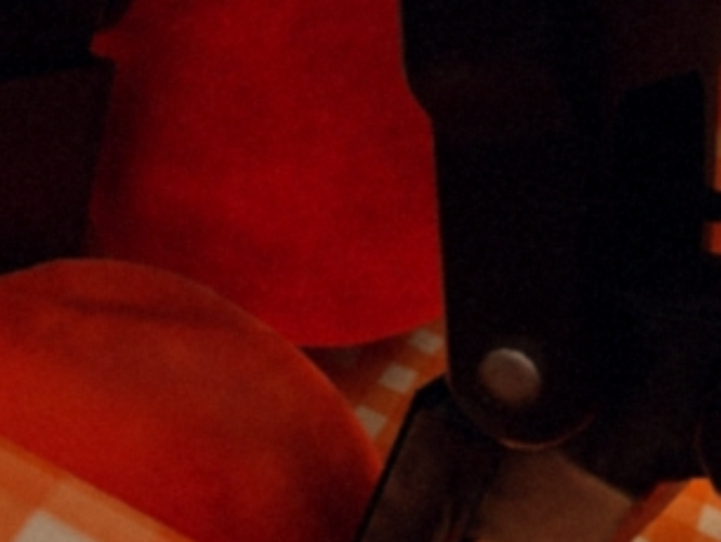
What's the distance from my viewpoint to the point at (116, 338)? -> Roughly 10.7 cm from the viewpoint.
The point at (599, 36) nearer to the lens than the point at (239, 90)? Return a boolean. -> true
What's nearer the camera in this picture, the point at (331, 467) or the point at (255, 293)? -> The point at (331, 467) is closer.
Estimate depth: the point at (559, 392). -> Somewhere near 7.9 cm.
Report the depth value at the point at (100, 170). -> It's 14.6 cm away.
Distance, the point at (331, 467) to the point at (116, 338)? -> Roughly 2.5 cm in a straight line.
